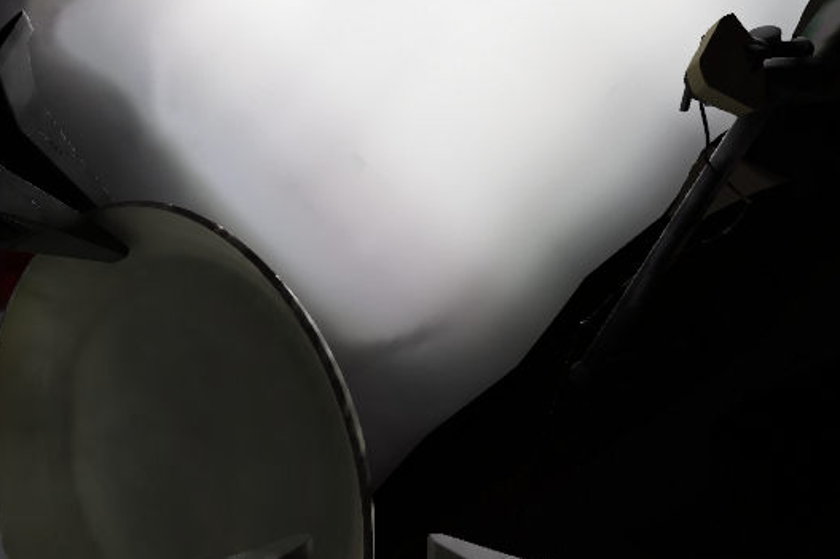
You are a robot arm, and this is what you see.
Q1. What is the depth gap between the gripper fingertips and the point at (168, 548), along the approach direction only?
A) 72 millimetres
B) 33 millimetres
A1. A

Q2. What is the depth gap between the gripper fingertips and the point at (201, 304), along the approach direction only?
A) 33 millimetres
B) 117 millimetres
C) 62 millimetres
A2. C

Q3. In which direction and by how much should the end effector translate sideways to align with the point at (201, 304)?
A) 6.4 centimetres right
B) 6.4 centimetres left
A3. B

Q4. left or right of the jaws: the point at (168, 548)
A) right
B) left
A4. B

